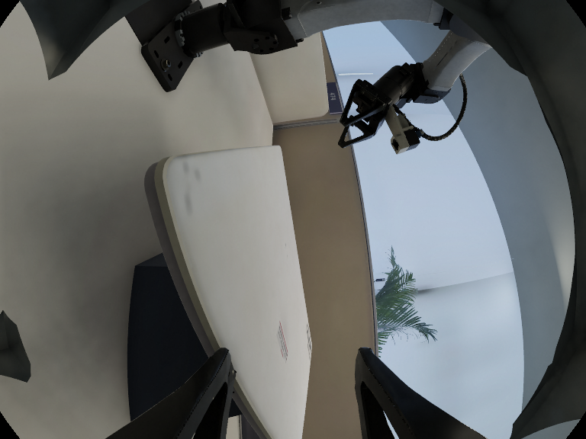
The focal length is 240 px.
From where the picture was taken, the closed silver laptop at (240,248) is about 5.1 inches away.
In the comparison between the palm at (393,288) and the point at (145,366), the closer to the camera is the point at (145,366).
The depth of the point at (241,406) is 4.4 inches.
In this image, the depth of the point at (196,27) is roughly 8.4 inches.
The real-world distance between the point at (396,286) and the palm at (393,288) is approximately 1.1 inches.
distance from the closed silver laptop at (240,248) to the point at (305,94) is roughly 28.7 inches
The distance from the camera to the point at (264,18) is 8.4 inches.
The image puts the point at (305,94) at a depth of 28.3 inches.
